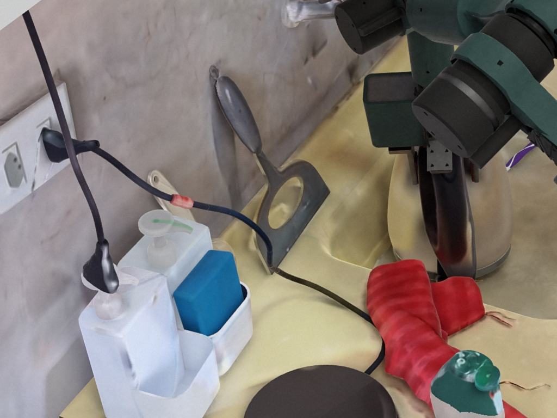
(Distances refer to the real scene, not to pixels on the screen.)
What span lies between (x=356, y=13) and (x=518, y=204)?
53.6 centimetres

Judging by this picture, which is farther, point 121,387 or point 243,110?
point 243,110

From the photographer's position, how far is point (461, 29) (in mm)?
1008

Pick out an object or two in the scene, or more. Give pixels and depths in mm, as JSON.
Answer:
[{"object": "hanging black plug", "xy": [100, 277], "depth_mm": 1055}, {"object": "red cloth", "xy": [416, 338], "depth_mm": 1246}, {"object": "grey squeegee", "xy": [309, 201], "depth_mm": 1468}, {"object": "black kettle cord", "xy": [95, 143], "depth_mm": 1103}]

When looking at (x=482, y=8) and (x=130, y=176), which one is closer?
(x=482, y=8)

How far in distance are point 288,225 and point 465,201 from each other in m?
0.206

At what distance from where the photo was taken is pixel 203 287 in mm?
1224

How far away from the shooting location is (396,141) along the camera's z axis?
135.2cm

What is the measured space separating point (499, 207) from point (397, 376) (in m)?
0.311

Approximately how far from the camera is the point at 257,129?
4.562ft

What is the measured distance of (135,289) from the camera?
1.185 meters

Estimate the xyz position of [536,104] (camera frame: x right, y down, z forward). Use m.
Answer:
(0.188, -0.076, 0.897)

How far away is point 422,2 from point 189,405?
0.442 meters

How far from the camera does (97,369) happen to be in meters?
1.186

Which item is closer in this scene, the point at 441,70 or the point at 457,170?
the point at 441,70

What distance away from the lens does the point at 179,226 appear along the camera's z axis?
1.199m

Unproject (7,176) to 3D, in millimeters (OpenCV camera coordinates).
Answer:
(-240, -29, 1090)

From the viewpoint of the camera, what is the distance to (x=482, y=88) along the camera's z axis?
890 mm
